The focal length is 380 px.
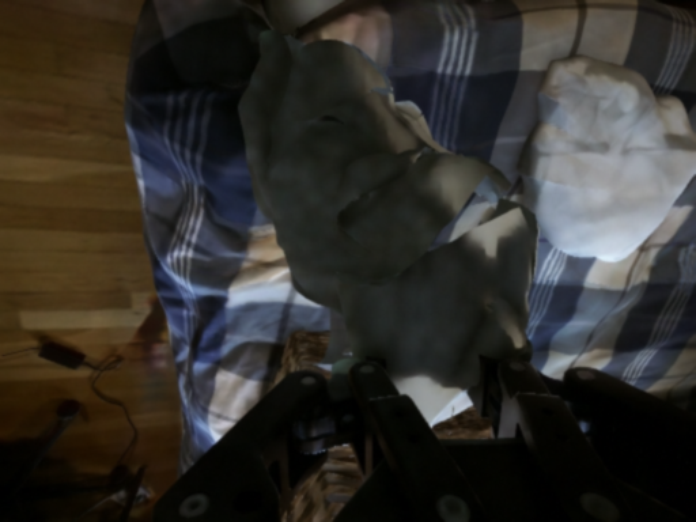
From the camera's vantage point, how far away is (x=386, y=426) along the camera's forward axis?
0.09m

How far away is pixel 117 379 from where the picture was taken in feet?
4.14

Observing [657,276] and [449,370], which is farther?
[657,276]

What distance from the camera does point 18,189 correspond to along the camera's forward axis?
3.087 ft

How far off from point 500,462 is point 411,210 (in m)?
0.08

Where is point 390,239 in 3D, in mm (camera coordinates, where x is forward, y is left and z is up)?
(139, -15, 8)

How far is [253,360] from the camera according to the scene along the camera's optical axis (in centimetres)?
54.4

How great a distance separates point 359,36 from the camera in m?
0.37

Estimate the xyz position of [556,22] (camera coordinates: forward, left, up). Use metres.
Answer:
(0.388, -0.211, 0.241)

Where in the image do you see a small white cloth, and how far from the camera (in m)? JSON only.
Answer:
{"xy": [586, 176], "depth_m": 0.426}

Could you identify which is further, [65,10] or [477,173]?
[65,10]

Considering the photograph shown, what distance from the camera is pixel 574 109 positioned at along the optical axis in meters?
0.40

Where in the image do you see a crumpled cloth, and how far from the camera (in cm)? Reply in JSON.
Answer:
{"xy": [381, 173], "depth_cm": 15.7}

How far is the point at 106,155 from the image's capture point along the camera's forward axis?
96.0cm

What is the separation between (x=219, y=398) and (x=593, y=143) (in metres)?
0.59

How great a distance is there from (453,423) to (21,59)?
110.9 centimetres

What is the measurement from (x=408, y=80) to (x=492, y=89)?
9.5 centimetres

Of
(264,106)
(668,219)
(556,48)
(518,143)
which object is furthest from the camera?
(668,219)

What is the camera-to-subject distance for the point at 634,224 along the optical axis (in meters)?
0.45
